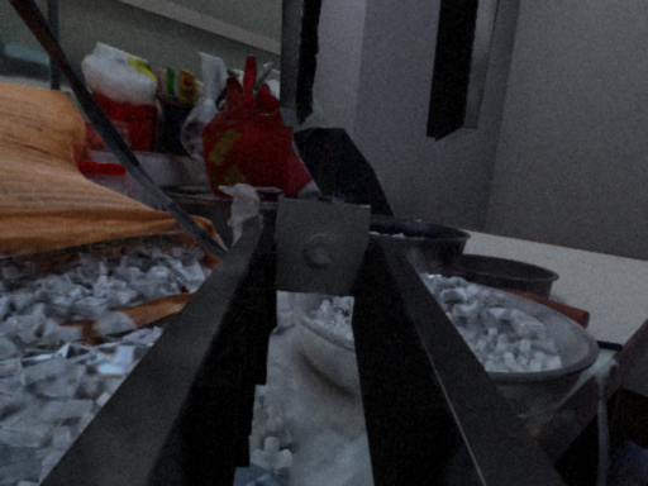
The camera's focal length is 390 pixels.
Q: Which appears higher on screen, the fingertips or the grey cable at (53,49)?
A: The grey cable at (53,49)
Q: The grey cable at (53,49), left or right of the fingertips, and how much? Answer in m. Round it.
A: Left 0.15 meters
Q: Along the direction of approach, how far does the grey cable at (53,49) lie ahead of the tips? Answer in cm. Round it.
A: 17 centimeters
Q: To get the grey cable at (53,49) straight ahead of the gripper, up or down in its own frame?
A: Up
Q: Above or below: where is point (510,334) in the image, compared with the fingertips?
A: Below
